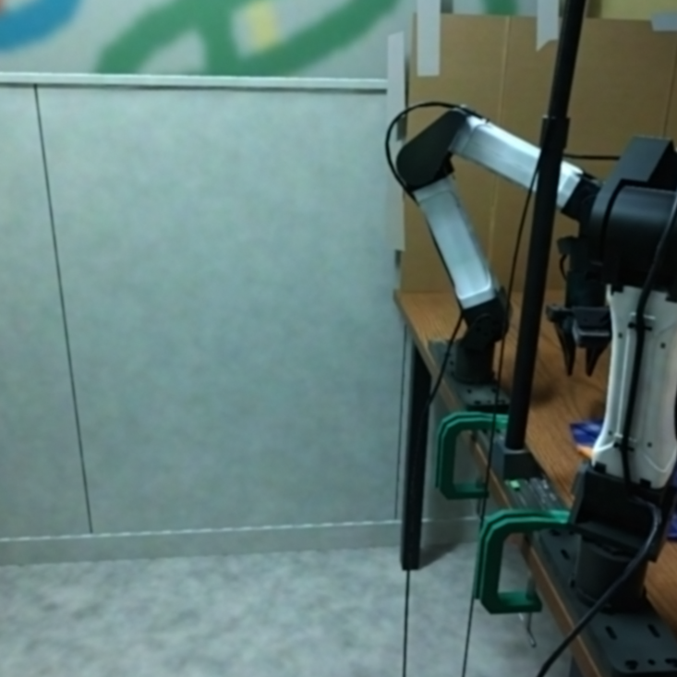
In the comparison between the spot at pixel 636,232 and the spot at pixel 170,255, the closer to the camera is the spot at pixel 636,232.
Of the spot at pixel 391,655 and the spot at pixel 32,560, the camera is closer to the spot at pixel 391,655.
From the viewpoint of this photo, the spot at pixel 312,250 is 1.66 m away.
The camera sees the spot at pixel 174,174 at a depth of 1.57 m.
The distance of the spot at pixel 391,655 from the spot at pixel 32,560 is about 0.96 m.
